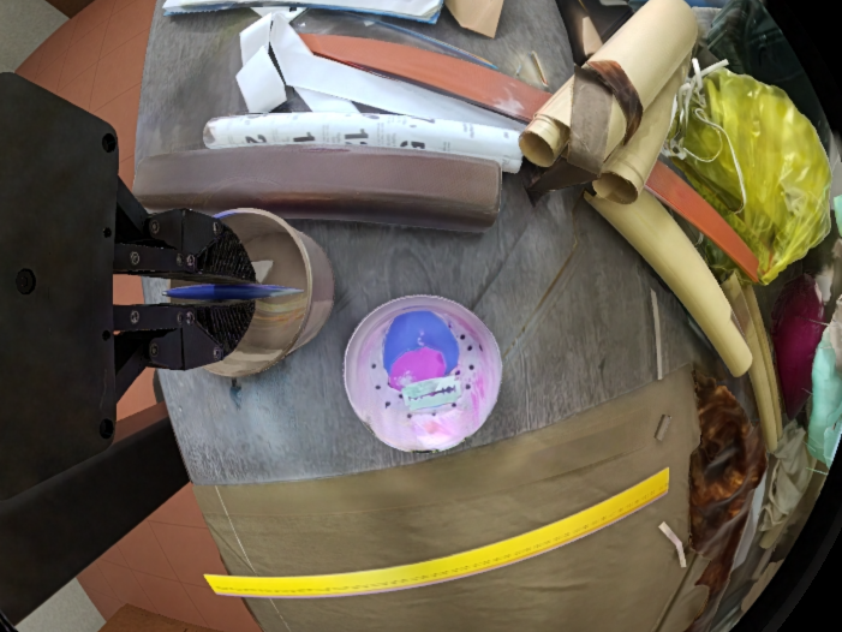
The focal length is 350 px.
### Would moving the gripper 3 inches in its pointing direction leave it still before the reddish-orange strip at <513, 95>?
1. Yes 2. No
2.

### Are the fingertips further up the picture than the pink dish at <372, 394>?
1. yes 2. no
1.

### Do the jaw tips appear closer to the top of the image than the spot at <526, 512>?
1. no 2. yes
2.

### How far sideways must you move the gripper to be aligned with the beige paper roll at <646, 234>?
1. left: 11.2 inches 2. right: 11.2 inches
2.

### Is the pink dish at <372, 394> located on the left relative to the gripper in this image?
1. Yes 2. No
2.

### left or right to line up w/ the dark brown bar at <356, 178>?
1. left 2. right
2.

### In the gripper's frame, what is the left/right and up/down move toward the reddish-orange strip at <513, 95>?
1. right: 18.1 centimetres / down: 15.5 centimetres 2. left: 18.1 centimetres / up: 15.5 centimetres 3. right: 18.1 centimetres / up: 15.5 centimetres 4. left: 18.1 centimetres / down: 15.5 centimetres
3.

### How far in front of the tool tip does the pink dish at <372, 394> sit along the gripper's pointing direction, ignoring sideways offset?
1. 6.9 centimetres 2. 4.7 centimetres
1.

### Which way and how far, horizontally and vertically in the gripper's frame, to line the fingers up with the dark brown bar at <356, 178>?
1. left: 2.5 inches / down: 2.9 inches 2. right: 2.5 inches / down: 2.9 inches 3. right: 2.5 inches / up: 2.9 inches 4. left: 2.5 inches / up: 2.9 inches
3.

